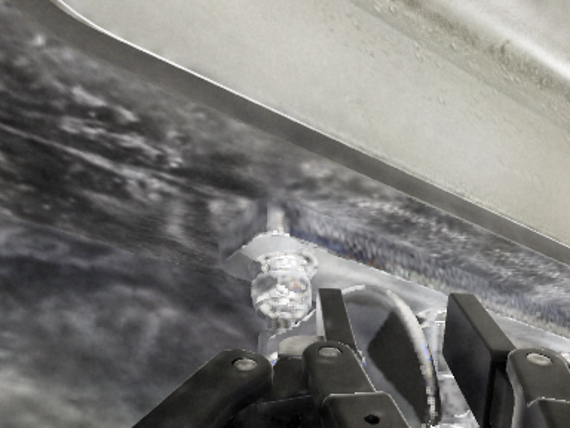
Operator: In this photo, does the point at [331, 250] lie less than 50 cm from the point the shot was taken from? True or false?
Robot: true
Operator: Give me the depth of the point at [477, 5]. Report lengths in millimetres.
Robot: roughly 312 mm
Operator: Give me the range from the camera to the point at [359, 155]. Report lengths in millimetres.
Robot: roughly 226 mm
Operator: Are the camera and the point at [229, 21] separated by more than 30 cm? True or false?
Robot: false
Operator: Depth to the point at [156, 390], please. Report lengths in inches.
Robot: roughly 10.2 in
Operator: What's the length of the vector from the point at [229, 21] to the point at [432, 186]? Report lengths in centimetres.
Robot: roughly 11.2 cm
